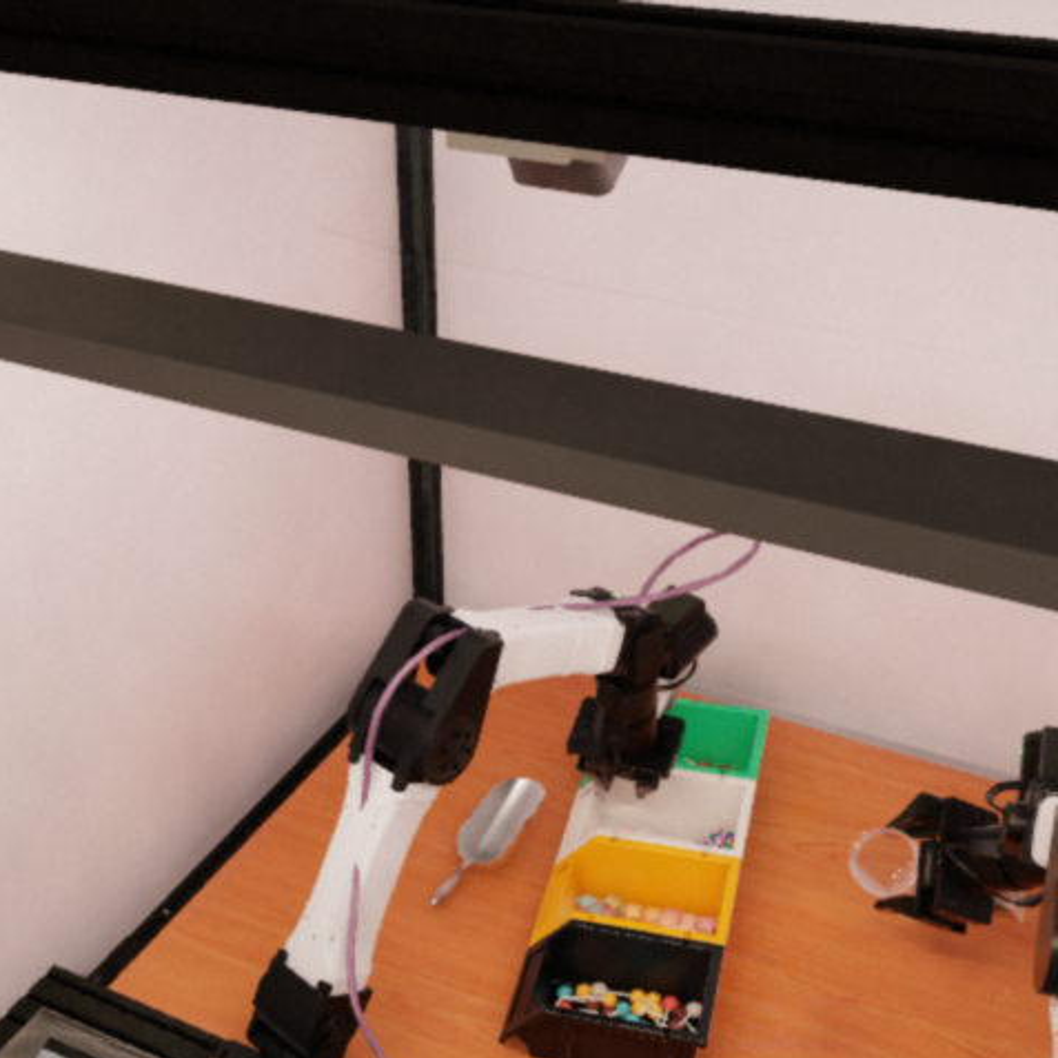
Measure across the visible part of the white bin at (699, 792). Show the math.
True size ≈ 18.6 cm
Edge pixels: (570, 817), (751, 812)
Size in pixels = √((751 - 570)² + (817 - 812)²) = 181 px
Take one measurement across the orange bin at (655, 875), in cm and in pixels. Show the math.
True size ≈ 18.6 cm
Edge pixels: (546, 890), (736, 888)
Size in pixels = √((736 - 546)² + (890 - 888)²) = 190 px
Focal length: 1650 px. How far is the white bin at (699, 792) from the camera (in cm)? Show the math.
Distance from the camera = focal length · true size / size in pixels = 1650 · 18.6 / 181 = 169.6 cm
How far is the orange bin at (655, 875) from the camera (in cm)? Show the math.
Distance from the camera = focal length · true size / size in pixels = 1650 · 18.6 / 190 = 161.5 cm
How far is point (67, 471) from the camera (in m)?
1.43
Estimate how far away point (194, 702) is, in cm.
171.7
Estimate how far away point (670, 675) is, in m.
1.54
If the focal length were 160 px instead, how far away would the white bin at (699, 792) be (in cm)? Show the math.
Distance from the camera = focal length · true size / size in pixels = 160 · 18.6 / 181 = 16.4 cm
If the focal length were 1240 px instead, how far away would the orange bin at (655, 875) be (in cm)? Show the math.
Distance from the camera = focal length · true size / size in pixels = 1240 · 18.6 / 190 = 121.4 cm
